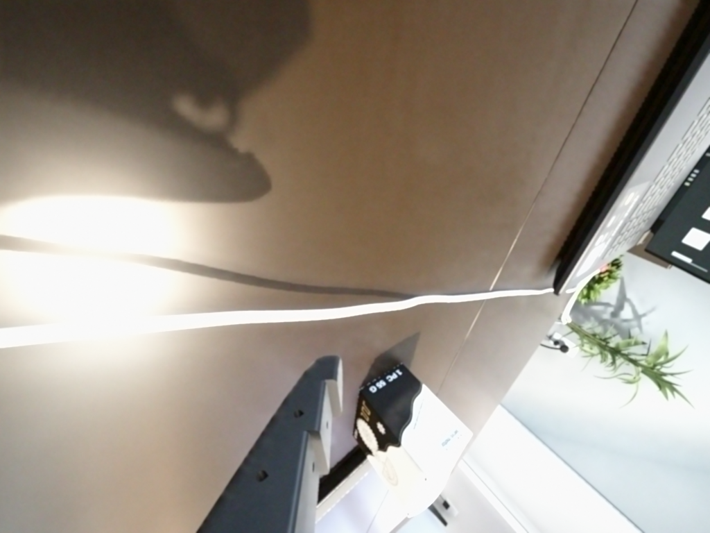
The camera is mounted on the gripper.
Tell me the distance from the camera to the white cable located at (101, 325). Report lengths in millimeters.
63
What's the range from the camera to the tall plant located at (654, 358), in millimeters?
1139
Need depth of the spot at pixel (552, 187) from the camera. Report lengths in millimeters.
210
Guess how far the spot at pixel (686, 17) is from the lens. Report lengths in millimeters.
196
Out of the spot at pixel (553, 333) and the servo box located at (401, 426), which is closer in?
servo box located at (401, 426)
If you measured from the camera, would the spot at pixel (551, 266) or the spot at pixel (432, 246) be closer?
spot at pixel (432, 246)
